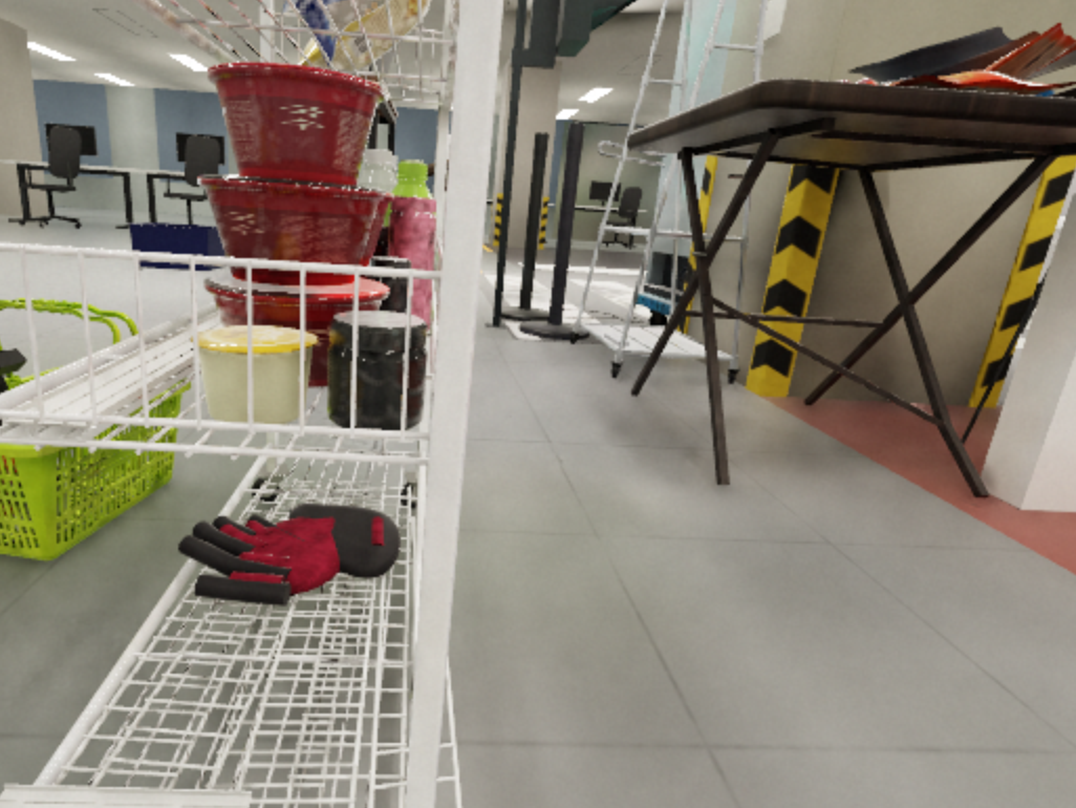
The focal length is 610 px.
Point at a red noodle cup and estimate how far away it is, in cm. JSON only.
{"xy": [263, 118], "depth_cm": 37.8}
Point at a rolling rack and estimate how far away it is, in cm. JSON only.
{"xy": [647, 343], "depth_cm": 217.4}
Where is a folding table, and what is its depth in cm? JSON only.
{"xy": [873, 131], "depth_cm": 111.2}
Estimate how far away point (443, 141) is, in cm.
88.0
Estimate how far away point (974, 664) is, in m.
0.755
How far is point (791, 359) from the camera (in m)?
1.873
